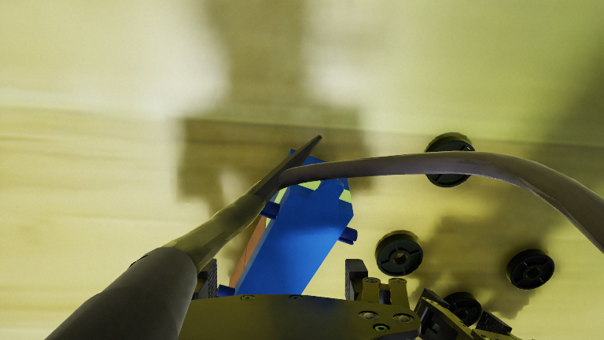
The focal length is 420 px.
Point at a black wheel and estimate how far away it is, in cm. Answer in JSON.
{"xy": [542, 264], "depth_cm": 24.7}
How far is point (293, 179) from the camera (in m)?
0.076
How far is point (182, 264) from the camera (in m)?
0.042
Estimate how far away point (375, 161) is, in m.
0.068
